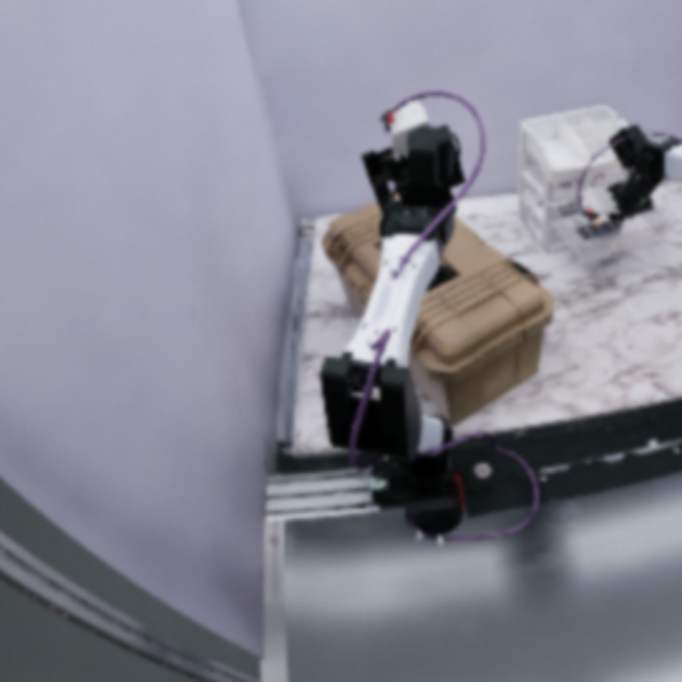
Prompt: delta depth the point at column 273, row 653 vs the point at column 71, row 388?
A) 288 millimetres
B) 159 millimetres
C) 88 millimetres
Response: A) 288 millimetres

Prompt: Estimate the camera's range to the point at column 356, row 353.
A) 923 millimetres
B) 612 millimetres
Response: B) 612 millimetres

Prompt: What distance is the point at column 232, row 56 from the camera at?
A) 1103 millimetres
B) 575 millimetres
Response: A) 1103 millimetres

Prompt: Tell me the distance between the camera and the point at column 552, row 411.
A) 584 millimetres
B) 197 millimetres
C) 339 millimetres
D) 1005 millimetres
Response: D) 1005 millimetres

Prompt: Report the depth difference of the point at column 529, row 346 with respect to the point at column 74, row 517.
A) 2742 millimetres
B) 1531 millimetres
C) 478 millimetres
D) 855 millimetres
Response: C) 478 millimetres

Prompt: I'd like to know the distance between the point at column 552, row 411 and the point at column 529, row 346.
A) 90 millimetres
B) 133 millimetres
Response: B) 133 millimetres

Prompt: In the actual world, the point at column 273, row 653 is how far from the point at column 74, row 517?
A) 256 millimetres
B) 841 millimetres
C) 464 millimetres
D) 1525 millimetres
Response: C) 464 millimetres

